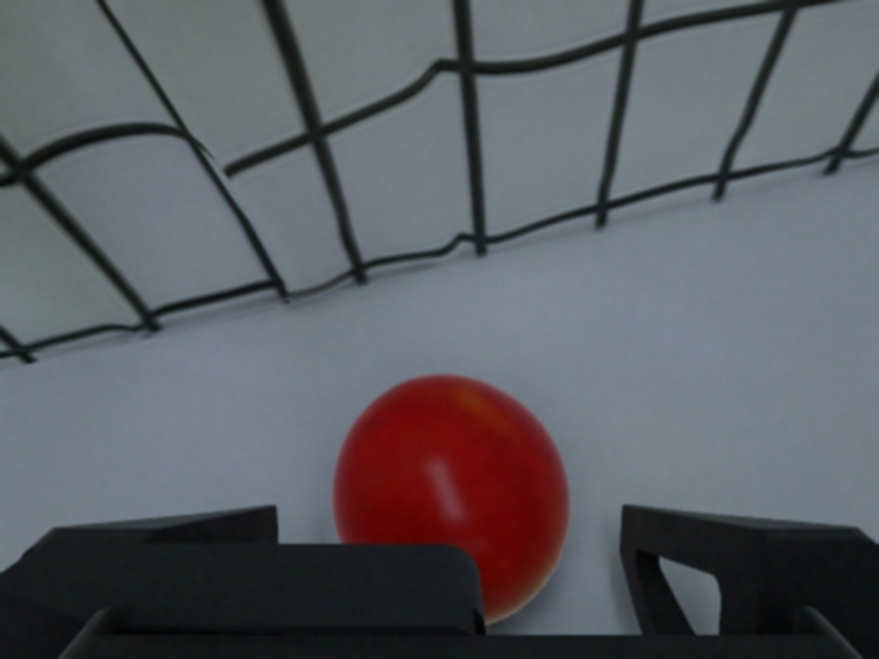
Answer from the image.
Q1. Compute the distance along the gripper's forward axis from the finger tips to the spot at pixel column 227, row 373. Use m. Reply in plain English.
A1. About 0.088 meters.

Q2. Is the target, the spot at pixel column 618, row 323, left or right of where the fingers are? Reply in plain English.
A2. Easy: right.

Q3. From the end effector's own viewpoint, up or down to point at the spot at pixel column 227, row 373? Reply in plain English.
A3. Up, toward the spot at pixel column 227, row 373.

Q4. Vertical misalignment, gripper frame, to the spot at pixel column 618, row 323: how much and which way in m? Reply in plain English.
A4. Around 0.037 meters up, I think.

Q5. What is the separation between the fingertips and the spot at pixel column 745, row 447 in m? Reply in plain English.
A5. That's about 0.120 meters.

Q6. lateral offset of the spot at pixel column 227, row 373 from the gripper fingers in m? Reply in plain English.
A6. Probably 0.082 meters to the left.

